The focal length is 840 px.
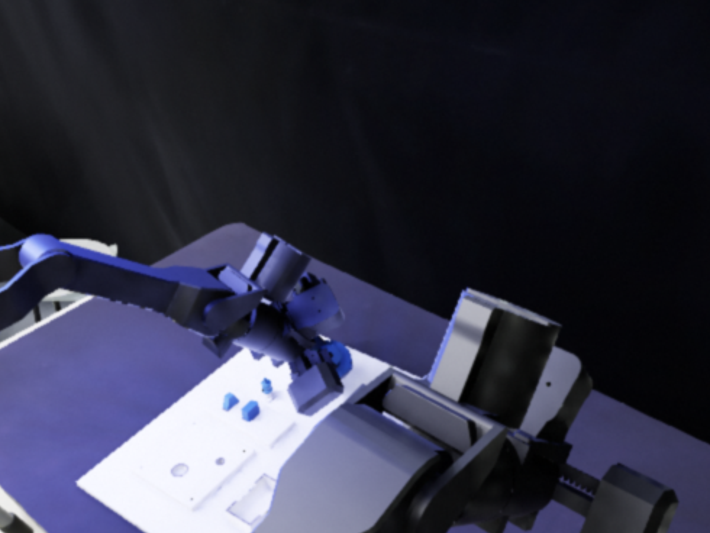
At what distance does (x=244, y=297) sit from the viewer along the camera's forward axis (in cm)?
89.4

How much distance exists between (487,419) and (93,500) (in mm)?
733

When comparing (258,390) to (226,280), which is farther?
(258,390)

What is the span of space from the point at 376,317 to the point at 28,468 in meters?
0.522

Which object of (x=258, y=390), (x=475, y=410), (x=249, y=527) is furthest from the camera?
(x=258, y=390)

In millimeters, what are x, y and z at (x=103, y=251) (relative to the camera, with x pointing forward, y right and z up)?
(2130, -640, 39)

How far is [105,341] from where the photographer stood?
4.173 ft

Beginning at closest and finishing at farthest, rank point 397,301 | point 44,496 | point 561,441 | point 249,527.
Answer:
point 561,441 < point 249,527 < point 44,496 < point 397,301

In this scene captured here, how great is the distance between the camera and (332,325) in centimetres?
100.1

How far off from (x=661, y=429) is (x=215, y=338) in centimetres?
55.5

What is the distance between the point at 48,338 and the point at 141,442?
31.3 cm

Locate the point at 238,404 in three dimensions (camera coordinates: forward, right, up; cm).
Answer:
(110.8, -15.4, -18.3)

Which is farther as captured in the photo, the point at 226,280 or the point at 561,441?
the point at 226,280

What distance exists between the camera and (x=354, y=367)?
1164 mm

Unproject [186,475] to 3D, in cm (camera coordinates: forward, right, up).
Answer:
(101.2, -20.4, -25.3)

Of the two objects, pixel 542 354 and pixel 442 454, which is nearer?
pixel 442 454

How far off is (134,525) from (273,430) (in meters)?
0.200

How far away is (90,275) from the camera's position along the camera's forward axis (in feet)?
2.584

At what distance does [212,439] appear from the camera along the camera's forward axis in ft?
3.474

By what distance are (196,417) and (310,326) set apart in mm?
230

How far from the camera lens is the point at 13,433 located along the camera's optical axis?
1119 millimetres

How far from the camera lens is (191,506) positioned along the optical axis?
0.972 meters

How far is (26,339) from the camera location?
1.292 metres
